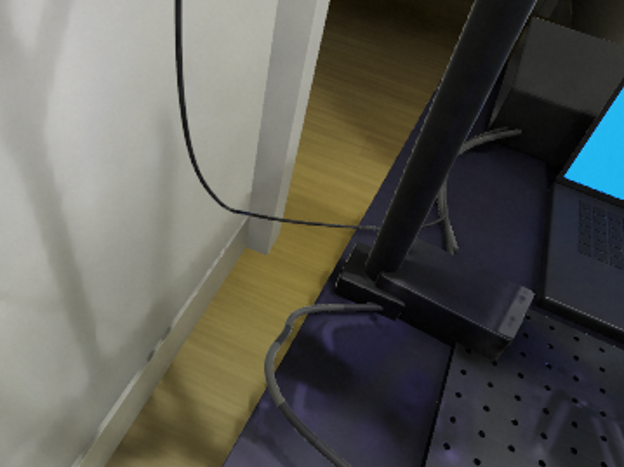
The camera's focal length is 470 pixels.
<question>Say the depth of the black rectangular block at pixel (445, 304). Report lengths in cm. No need to be exact. Format: JSON</question>
<answer>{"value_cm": 44}</answer>
<question>Tell me how far into the scene the spot at pixel (480, 256) sits, measured from the camera. Report lengths in cm. No need to be exact. Format: JSON</question>
<answer>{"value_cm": 56}</answer>
<question>I need the depth offset of the spot at pixel (183, 250) relative to the spot at pixel (513, 320), please. Report lengths in cm. No need to be exact. Format: JSON</question>
<answer>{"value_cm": 58}</answer>
<question>Depth estimate for the spot at pixel (513, 360), please. Report lengths in cm. No need to be exact. Format: JSON</question>
<answer>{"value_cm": 45}</answer>
<question>is the spot at pixel (251, 141) behind the spot at pixel (4, 197) depth-wise
Format: JSON</question>
<answer>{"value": true}</answer>
<question>Looking at this photo, what's the depth of the spot at pixel (518, 236) in cm? No need to be exact. Format: JSON</question>
<answer>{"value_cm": 60}</answer>
